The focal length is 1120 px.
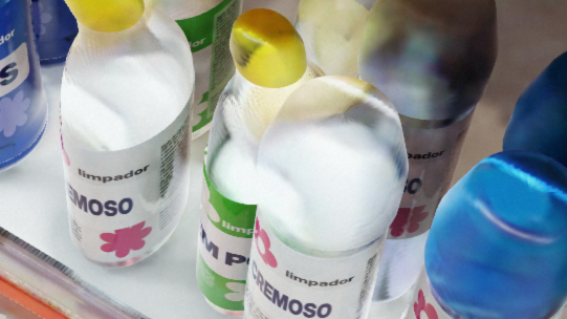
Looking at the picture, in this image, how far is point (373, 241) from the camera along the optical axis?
0.416 metres

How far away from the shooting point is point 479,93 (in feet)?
1.451

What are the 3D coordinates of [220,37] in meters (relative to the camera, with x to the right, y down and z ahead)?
(-0.031, -0.061, 0.567)

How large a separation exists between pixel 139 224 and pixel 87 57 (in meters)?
0.107

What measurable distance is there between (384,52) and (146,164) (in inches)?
5.19

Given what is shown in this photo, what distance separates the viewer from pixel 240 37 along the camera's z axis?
15.80 inches

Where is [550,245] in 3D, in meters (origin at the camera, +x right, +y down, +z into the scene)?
(0.085, 0.027, 0.355)

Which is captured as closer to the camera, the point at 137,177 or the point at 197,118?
the point at 137,177

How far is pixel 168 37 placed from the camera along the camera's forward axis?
47.4 cm

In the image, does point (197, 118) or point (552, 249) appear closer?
point (552, 249)

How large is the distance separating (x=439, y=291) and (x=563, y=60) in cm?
9.5

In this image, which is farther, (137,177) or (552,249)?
(137,177)

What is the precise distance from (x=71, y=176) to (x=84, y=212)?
0.024 meters

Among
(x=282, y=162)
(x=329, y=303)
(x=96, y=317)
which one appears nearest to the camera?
(x=282, y=162)

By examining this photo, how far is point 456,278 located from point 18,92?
27.9 cm

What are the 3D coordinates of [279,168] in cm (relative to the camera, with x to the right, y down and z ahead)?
(-0.1, 0.3, 38.5)

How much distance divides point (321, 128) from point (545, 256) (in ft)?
0.279

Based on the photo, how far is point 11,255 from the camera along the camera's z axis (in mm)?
587

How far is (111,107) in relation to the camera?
469 mm

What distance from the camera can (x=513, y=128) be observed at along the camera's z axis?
16.43 inches

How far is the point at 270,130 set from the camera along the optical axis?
392mm

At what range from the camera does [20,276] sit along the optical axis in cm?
60.0

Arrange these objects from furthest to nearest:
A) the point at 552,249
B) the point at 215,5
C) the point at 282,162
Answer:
the point at 215,5, the point at 282,162, the point at 552,249
